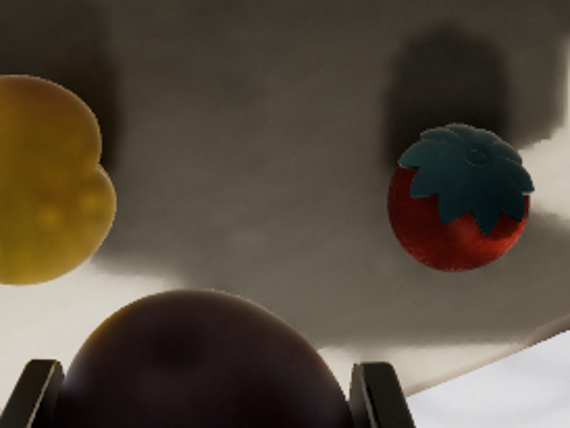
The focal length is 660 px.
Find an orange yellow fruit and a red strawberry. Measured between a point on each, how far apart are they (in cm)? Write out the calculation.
Orange yellow fruit: at (40, 198), depth ~ 16.6 cm
Red strawberry: at (458, 212), depth ~ 17.1 cm
Difference in the image plane ~ 11.1 cm
Depth difference = 17.1 - 16.6 = 0.5 cm
Distance = sqrt(difference in the image plane**2 + depth difference**2) = sqrt(11.1**2 + 0.5**2) = 11.1 cm
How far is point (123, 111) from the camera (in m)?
0.203
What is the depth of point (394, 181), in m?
0.189
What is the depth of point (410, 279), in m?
0.226
